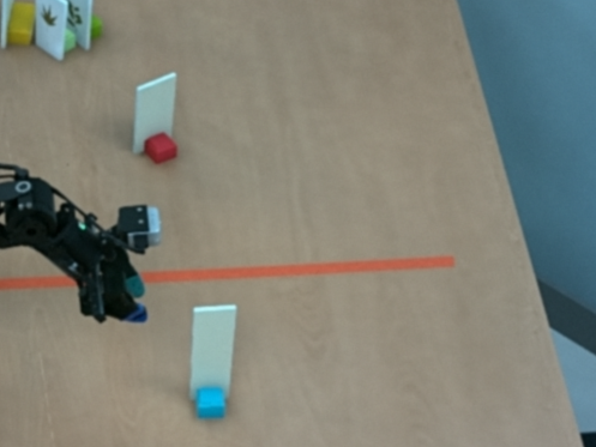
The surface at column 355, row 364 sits 4.23 m from the camera.
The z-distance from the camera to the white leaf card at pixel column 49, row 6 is 4.63 m.
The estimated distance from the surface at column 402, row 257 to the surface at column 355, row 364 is 0.21 m.
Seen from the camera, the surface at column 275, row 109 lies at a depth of 4.60 m.
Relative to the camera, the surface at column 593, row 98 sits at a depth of 5.12 m.
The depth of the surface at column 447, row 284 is 4.36 m.
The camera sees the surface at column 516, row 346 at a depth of 4.28 m.
